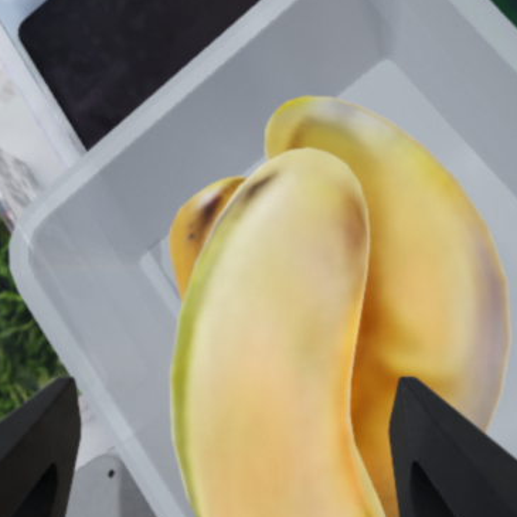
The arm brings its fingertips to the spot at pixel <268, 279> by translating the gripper 1 centimetre to the right, 0 centimetres up and 4 centimetres forward.
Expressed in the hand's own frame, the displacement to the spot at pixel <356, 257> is 3 centimetres to the right, 0 centimetres up and 4 centimetres forward.
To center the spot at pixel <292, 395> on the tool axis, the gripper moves 1 centimetre to the right and 2 centimetres down.
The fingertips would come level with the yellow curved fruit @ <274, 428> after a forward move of 2 centimetres.
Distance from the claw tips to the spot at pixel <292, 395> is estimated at 3 centimetres.
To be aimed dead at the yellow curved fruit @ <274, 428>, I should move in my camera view down.
